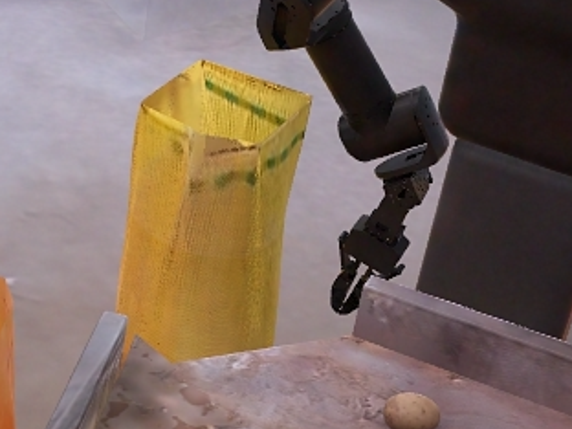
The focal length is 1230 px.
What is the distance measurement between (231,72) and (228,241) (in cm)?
25.8

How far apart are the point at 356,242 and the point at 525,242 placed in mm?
414

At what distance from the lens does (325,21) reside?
5.196ft

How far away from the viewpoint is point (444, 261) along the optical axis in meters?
1.449

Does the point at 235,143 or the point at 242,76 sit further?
the point at 242,76

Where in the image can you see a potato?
(418, 422)

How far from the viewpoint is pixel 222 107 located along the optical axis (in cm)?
180.1

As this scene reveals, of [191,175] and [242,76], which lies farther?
[242,76]

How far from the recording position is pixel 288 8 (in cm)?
151.8

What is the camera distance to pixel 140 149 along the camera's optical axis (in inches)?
66.35

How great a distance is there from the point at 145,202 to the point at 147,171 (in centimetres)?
4.7

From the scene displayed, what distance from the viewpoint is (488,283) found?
1.437 m

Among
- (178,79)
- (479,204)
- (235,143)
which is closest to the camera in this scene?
(479,204)

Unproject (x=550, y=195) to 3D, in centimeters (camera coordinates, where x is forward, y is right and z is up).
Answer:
(135.9, 28.6, 2.1)

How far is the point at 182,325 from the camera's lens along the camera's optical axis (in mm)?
1741

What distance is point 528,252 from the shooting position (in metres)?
1.399

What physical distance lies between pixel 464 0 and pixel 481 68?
83 mm

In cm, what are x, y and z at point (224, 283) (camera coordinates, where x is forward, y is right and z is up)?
(170.6, -8.5, -9.5)
